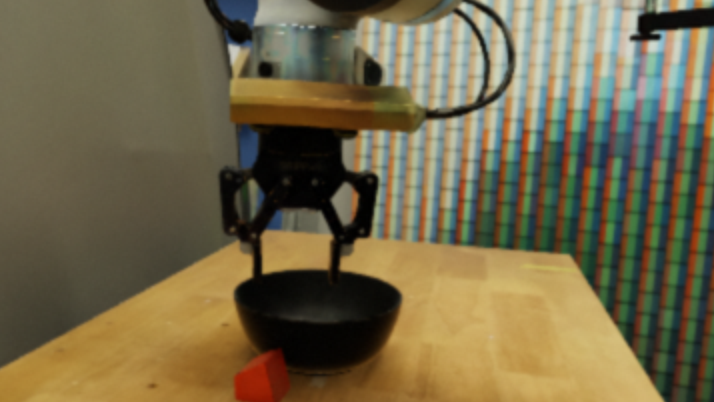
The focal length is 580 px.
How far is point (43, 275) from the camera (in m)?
0.66
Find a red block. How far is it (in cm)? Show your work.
Position in the image: (263, 377)
Edge pixels: (234, 378), (287, 378)
Size in pixels = 287 - 234 = 53 px
Real size ≈ 4.9 cm
Distance = focal length × real size / size in pixels = 580 × 4.9 / 53 = 53.6 cm
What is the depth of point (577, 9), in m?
1.16
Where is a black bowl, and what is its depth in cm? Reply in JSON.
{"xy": [287, 309], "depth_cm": 66.5}
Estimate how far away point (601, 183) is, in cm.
116.3
